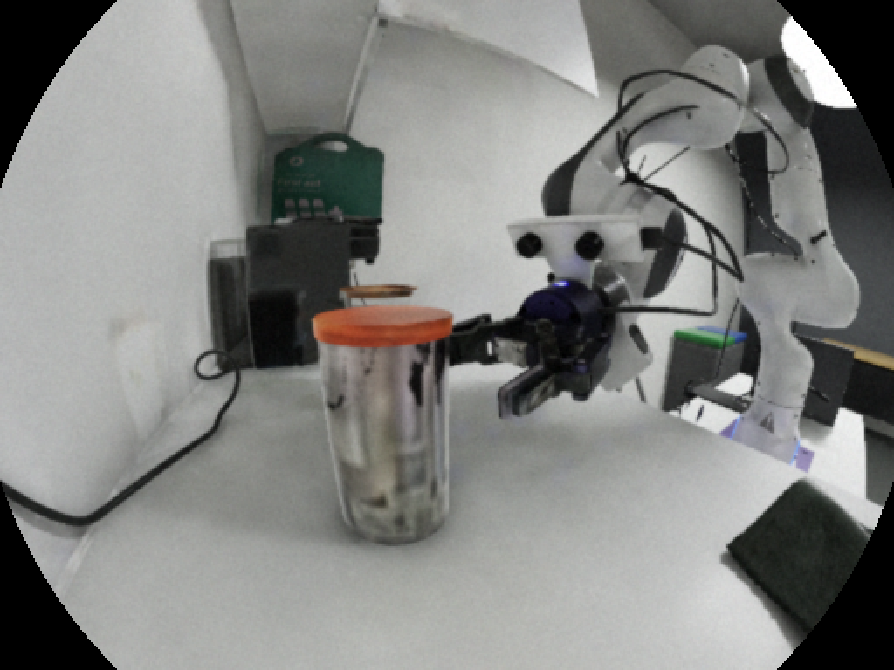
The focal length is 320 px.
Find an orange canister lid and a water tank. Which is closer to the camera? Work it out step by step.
Orange canister lid: at (425, 327), depth: about 14.5 cm
Water tank: at (236, 344), depth: about 46.4 cm
Depths: 14.5 < 46.4
Closer: orange canister lid
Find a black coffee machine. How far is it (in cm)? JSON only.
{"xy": [287, 281], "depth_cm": 47.6}
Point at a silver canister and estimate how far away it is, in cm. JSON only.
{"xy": [390, 400], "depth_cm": 14.6}
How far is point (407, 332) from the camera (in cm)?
14.1
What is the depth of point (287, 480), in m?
0.217
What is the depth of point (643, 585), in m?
0.116
